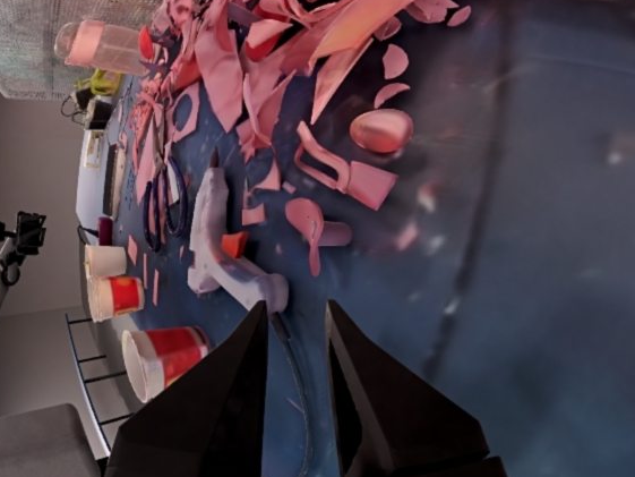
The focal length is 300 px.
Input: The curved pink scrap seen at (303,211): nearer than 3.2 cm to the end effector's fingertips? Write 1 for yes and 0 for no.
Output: 0
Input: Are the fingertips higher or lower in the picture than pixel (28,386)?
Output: The fingertips are higher in the picture.
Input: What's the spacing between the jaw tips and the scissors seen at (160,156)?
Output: The gap is 31.8 cm.
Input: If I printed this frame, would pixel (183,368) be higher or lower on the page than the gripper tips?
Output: Pixel (183,368) is lower in the frame.
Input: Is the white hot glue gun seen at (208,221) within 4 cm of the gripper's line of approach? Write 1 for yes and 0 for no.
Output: 0
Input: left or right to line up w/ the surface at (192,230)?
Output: My answer: left.
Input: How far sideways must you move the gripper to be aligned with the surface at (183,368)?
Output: About 11.8 cm to the left, I think.
